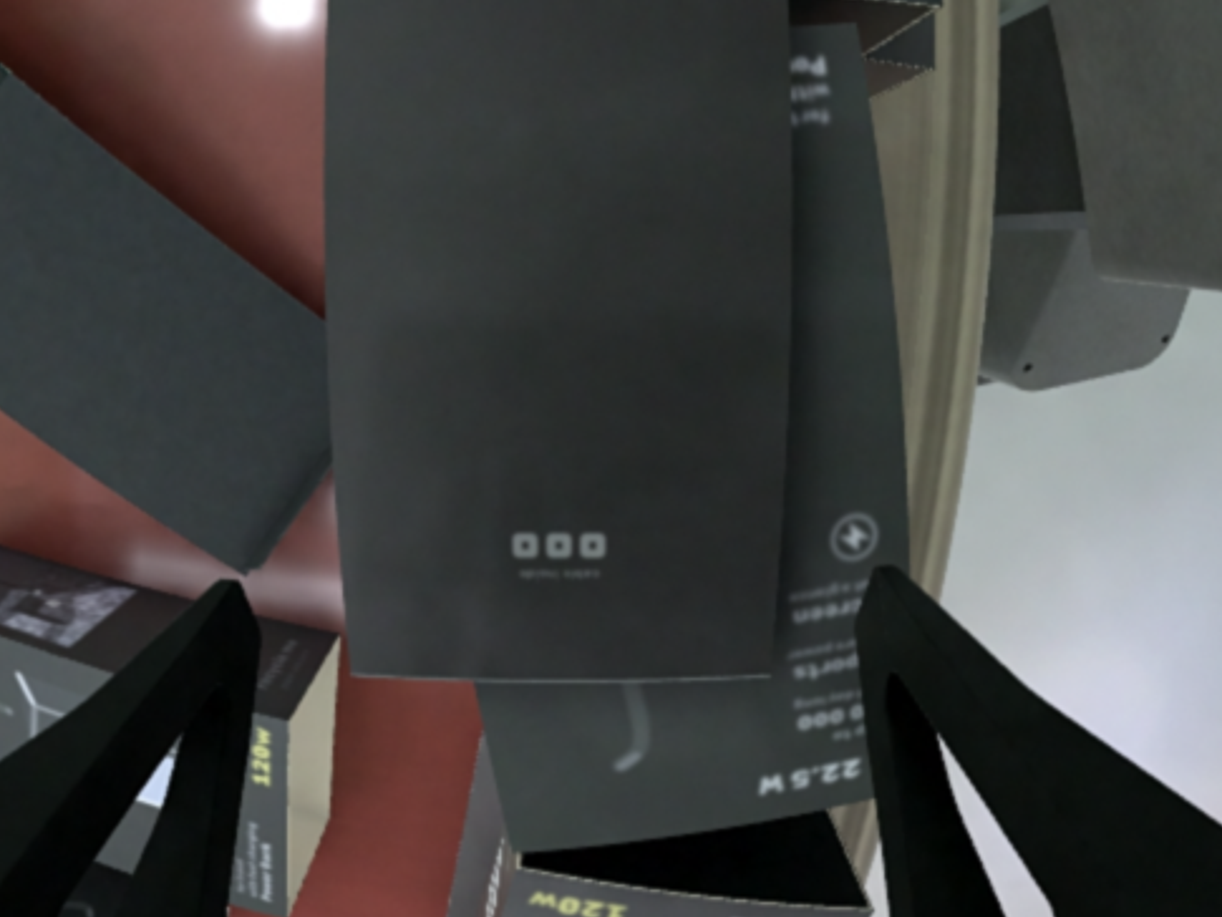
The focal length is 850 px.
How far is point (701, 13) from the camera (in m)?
0.146
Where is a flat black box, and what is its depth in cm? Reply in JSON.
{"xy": [479, 296], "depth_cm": 15.3}
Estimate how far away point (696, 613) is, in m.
0.162
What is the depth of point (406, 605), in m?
0.162
